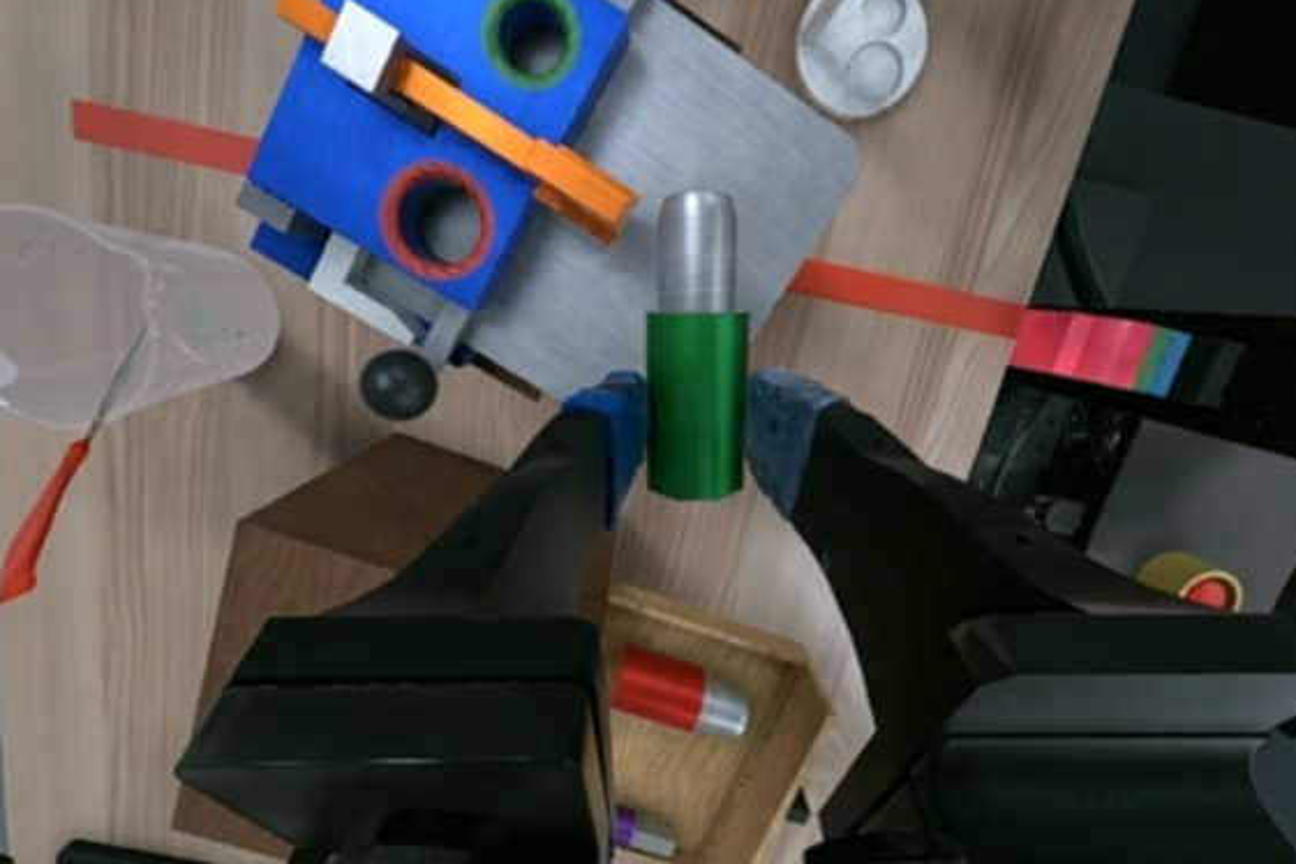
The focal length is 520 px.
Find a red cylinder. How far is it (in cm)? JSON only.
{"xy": [643, 684], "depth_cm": 23.3}
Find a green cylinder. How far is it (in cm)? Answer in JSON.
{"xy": [680, 433], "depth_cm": 10.8}
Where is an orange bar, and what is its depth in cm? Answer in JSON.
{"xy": [555, 167], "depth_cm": 12.6}
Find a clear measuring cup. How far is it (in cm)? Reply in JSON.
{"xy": [51, 310], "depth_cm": 24.7}
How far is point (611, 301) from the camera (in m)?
0.170
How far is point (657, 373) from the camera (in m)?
0.109
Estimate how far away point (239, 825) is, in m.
0.221
